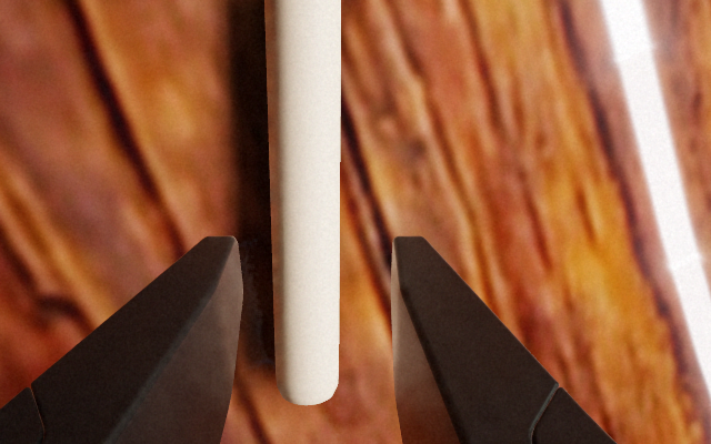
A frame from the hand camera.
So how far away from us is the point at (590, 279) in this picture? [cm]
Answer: 18.0 cm
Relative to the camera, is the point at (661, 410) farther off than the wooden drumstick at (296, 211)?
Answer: yes
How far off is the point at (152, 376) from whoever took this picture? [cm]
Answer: 6.1 cm
